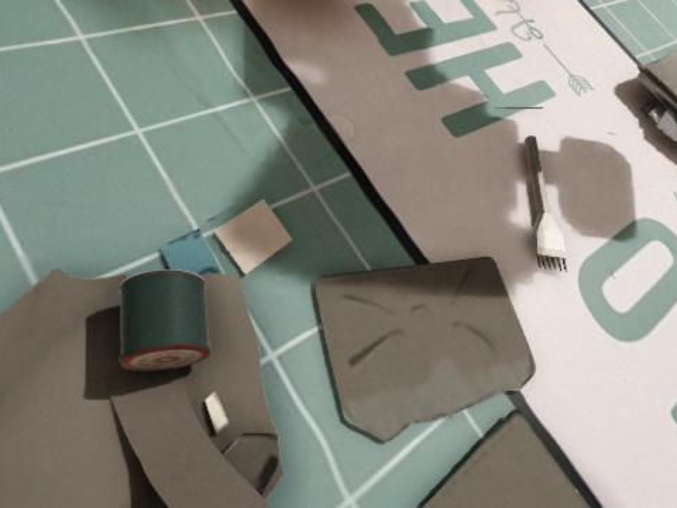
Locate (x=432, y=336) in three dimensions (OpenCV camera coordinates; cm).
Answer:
(4.0, 3.5, 20.4)

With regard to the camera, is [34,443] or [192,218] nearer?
[34,443]

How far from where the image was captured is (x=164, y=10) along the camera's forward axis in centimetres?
24.7

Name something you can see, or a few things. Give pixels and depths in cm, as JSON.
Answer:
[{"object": "dark green thread spool", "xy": [174, 297], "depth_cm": 15.3}, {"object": "pale pink-beige square", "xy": [247, 242], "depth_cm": 20.0}, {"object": "grey strip", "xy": [182, 467], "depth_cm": 14.7}]

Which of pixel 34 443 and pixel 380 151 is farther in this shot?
pixel 380 151

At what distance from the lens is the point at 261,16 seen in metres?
0.266

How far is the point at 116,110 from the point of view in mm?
213

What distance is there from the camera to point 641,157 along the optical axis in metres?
0.312

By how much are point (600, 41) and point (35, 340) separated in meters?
0.413

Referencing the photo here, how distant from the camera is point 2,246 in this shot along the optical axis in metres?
0.175

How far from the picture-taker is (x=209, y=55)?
0.242 meters

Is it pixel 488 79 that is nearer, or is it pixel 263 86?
pixel 263 86

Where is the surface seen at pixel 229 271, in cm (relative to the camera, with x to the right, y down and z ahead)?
(-4.3, 0.7, 19.4)

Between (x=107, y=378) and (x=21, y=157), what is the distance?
0.095m

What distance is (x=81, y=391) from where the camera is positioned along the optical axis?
157mm

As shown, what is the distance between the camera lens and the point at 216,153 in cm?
21.7

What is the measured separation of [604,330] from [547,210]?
0.068 m

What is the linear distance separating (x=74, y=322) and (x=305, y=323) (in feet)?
0.261
